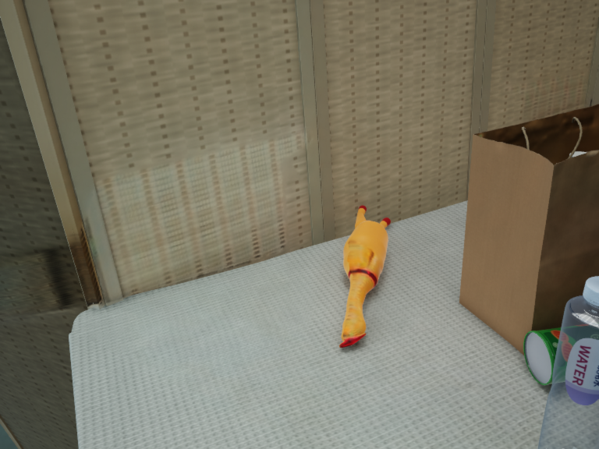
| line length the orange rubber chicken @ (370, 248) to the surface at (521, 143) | 29 cm |
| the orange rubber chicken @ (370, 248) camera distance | 89 cm |
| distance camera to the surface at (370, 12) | 102 cm |
